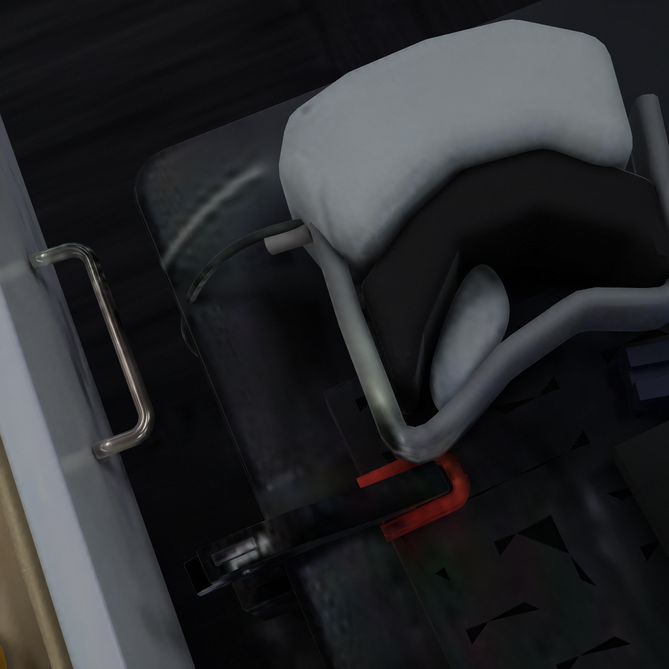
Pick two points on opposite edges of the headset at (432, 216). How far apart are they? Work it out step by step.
Real size: about 13.7 cm
Edge pixels: (347, 72), (523, 371)
Apparent size = sqrt((523 - 347)^2 + (371 - 72)^2) = 347 px
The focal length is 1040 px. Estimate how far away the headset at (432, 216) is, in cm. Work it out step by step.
Depth = focal length * real size / apparent size = 1040 * 13.7 / 347 = 41.1 cm
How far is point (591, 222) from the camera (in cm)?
40.2
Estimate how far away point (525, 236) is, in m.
0.424
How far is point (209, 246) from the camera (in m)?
0.486
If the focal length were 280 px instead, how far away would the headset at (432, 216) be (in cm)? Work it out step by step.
Depth = focal length * real size / apparent size = 280 * 13.7 / 347 = 11.1 cm
